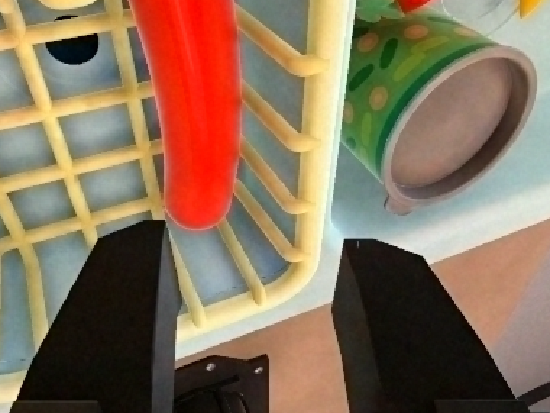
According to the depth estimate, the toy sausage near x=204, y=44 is 12.6cm from the camera.
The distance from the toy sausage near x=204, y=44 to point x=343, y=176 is 12.3cm.
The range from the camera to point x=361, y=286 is 8.4cm.
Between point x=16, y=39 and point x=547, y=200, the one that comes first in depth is point x=16, y=39.
